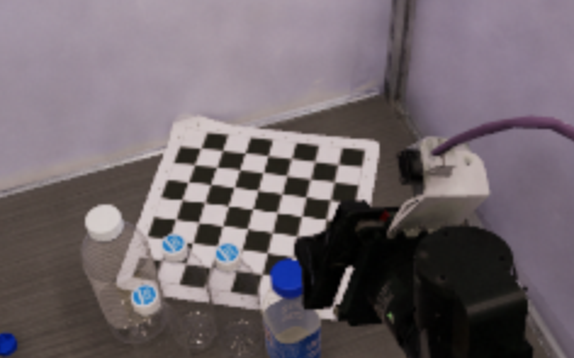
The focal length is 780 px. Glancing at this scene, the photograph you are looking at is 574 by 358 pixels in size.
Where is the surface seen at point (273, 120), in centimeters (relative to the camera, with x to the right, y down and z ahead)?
(-2.4, -9.8, 133.8)

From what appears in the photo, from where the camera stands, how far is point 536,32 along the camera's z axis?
930 mm

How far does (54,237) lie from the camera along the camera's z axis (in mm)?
1151

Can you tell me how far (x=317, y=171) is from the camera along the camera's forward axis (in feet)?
3.98

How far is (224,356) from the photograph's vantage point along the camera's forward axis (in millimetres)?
1014

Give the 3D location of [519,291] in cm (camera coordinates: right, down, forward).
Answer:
(12.9, 6.3, 44.6)

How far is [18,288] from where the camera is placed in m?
1.09

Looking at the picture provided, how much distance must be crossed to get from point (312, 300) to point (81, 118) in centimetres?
70.9

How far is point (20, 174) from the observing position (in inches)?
48.69

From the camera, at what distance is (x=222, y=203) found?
1179 millimetres

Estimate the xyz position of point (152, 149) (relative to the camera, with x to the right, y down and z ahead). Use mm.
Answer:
(-225, -48, 1296)

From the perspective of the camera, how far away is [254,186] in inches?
47.20

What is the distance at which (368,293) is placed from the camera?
1.896 ft
